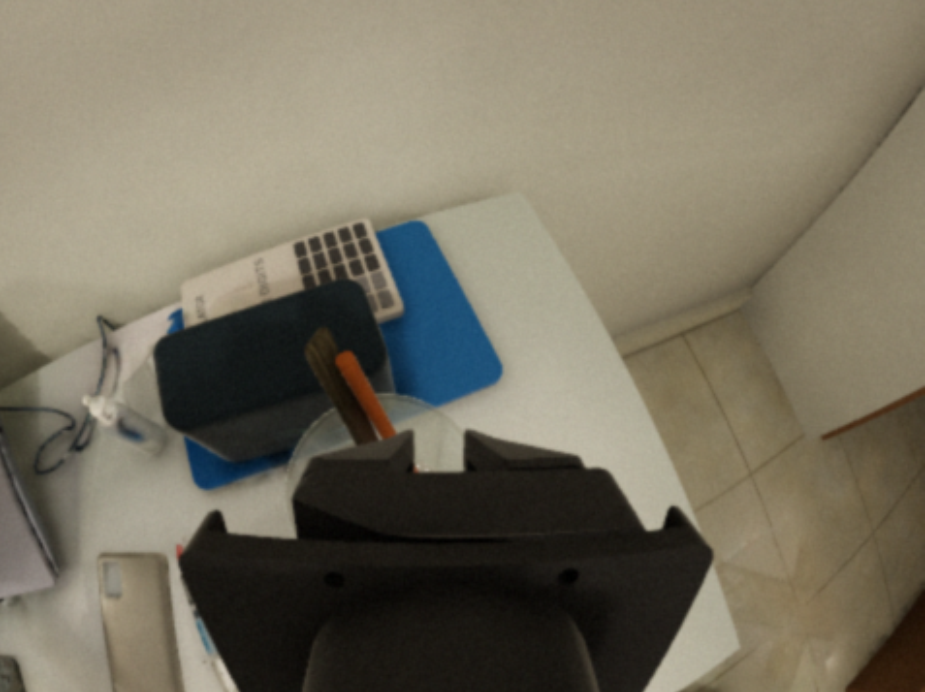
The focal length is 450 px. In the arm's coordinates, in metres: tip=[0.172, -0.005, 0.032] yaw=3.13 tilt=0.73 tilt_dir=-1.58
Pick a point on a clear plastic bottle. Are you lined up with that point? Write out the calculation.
Clear plastic bottle: pixel (134, 423)
Spot straight below the gripper: (435, 487)
Error right in the image ≈ -0.206 m
Error up in the image ≈ 0.028 m
Image right, in the arm's axes = (cos(yaw), sin(yaw)) = (cos(3.13), sin(3.13)) = (-1.000, 0.012)
Image up, in the arm's axes = (-sin(yaw), cos(yaw)) = (-0.012, -1.000)
Move = error right × image right + error up × image up = -0.206 × (-1.000, 0.012) + 0.028 × (-0.012, -1.000) = (0.206, -0.030) m
New position = tip + move = (0.172, -0.005) + (0.206, -0.030) = (0.378, -0.035) m
Length of the move = √(0.206² + (-0.030)²) = 0.208 m
Lined up (within 0.02 m)? 0.208 ≥ 0.02, so no
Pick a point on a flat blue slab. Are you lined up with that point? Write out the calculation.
Flat blue slab: pixel (448, 347)
Spot straight below the gripper: (435, 487)
Error right in the image ≈ 0.011 m
Error up in the image ≈ 0.103 m
Image right, in the arm's axes = (cos(yaw), sin(yaw)) = (cos(3.13), sin(3.13)) = (-1.000, 0.012)
Image up, in the arm's axes = (-sin(yaw), cos(yaw)) = (-0.012, -1.000)
Move = error right × image right + error up × image up = 0.011 × (-1.000, 0.012) + 0.103 × (-0.012, -1.000) = (-0.012, -0.103) m
New position = tip + move = (0.172, -0.005) + (-0.012, -0.103) = (0.160, -0.108) m
Length of the move = √((-0.012)² + (-0.103)²) = 0.104 m
Lined up (within 0.02 m)? 0.104 ≥ 0.02, so no
